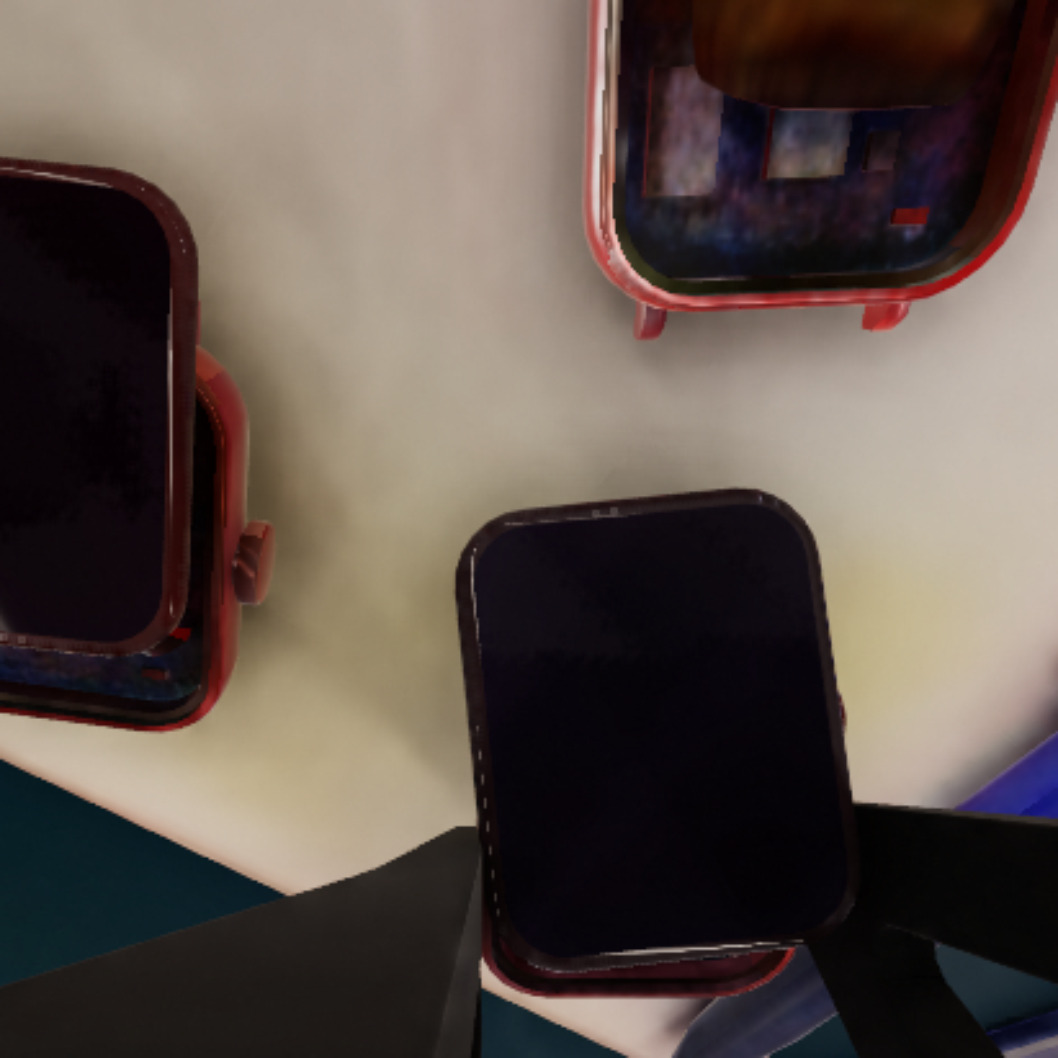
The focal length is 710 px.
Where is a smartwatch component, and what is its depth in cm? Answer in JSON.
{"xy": [611, 688], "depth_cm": 6.2}
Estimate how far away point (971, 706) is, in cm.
9.5
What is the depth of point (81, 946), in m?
0.12
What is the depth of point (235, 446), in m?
0.07
